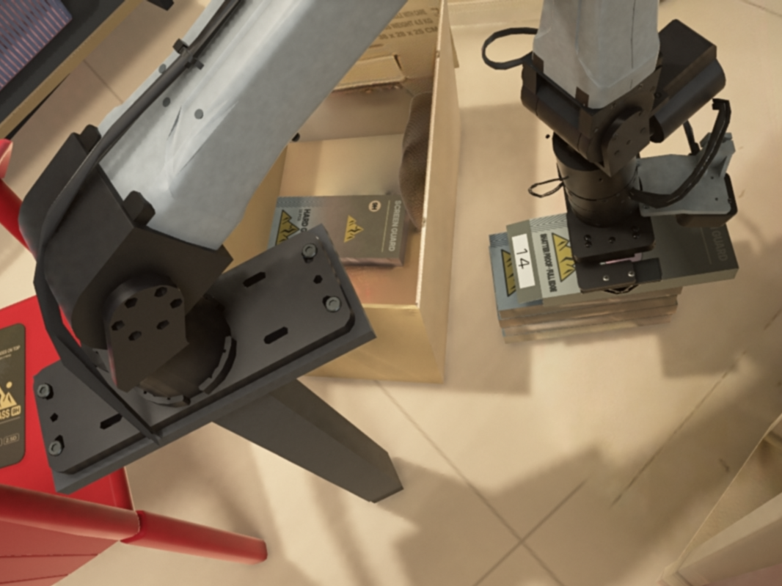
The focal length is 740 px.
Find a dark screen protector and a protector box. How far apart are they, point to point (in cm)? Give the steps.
Dark screen protector: pixel (6, 408), depth ≈ 72.2 cm
Protector box: pixel (614, 317), depth ≈ 81.3 cm
Offset in the image plane ≈ 63.2 cm
Depth offset = 81.3 - 72.2 = 9.1 cm
Distance = sqrt(offset in the image plane^2 + depth offset^2) = sqrt(63.2^2 + 9.1^2) = 63.9 cm
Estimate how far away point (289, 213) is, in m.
1.00
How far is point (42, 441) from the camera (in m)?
0.70
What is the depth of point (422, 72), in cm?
91.3
